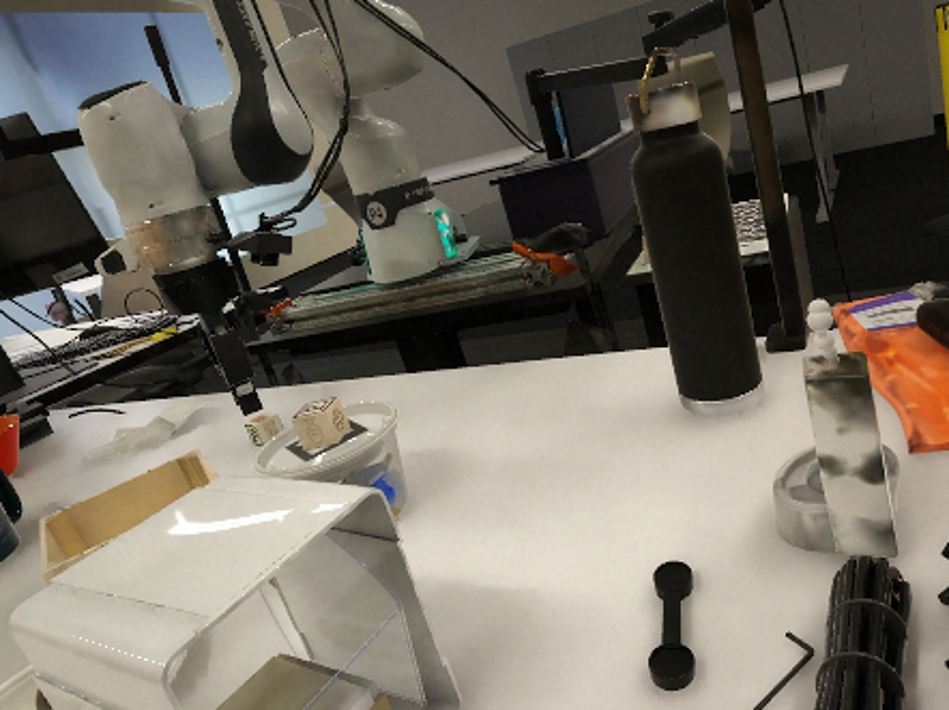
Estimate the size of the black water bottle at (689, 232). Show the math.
Physical size ≈ 23.9 cm
Opposite edges: (668, 126), (726, 416)
Size in pixels = √((726 - 668)² + (416 - 126)²) = 296 px
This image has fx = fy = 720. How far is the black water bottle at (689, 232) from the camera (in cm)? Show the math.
Depth = focal length · physical size / size in pixels = 720 · 23.9 / 296 = 58.1 cm
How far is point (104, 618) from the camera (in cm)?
28.1
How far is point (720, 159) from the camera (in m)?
0.555
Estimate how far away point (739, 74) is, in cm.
62.7
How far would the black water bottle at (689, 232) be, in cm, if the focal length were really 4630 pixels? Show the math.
Depth = focal length · physical size / size in pixels = 4630 · 23.9 / 296 = 373.8 cm
